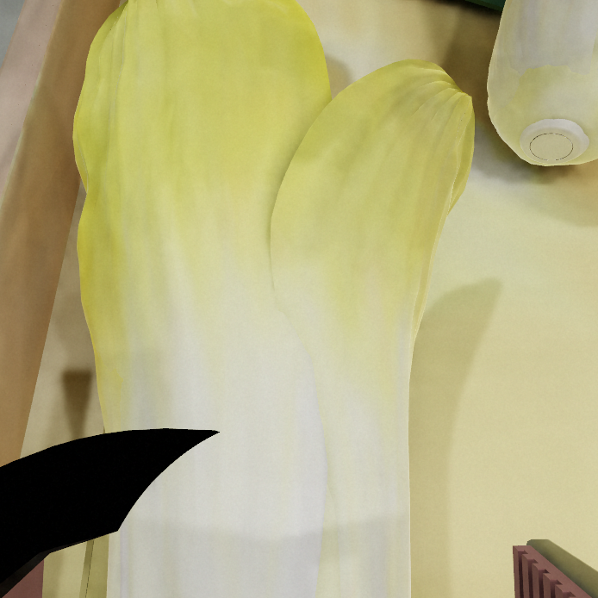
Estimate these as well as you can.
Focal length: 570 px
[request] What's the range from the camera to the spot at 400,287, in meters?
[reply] about 0.153 meters
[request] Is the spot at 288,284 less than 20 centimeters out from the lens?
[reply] yep
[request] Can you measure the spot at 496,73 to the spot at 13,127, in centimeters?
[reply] about 18.6 centimeters
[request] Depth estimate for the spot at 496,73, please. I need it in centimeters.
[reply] about 23.2 centimeters
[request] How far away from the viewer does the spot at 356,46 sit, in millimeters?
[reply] about 300 millimeters
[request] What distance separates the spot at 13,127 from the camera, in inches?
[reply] about 7.3 inches
